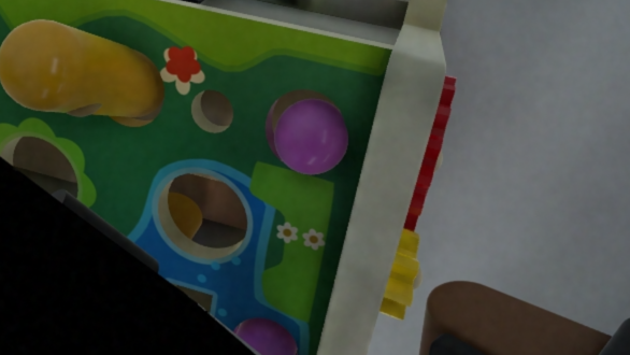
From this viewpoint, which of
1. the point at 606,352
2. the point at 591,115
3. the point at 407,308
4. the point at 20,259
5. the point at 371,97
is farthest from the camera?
the point at 407,308

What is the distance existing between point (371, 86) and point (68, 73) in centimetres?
6.2

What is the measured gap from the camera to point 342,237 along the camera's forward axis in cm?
14.0

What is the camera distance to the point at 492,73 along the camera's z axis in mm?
228

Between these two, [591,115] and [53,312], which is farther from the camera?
[591,115]

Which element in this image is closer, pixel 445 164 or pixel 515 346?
pixel 515 346

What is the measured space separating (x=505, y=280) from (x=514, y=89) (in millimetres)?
88

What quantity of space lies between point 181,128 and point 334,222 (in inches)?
1.75

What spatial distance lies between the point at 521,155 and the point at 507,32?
0.169ft

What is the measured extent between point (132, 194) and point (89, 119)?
2.2cm

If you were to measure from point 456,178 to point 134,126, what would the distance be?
5.98 inches

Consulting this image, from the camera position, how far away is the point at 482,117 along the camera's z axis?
9.27 inches

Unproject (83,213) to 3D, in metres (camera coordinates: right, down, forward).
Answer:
(-0.041, 0.006, 0.098)

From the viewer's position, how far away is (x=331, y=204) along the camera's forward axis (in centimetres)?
13.7

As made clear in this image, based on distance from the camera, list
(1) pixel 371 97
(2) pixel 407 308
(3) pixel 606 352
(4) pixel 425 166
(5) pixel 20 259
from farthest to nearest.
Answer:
(2) pixel 407 308, (4) pixel 425 166, (1) pixel 371 97, (3) pixel 606 352, (5) pixel 20 259

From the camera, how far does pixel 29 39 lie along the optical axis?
0.325ft

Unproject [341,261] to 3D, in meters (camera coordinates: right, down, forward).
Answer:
(0.005, 0.017, 0.117)

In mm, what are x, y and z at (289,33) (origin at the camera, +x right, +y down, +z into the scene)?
(-6, -32, 123)

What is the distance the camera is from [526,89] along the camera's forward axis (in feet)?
0.75

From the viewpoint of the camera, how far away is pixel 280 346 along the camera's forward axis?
152mm

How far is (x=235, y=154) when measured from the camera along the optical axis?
5.40 inches

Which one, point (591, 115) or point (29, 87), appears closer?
point (29, 87)

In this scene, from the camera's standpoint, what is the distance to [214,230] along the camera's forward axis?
245mm
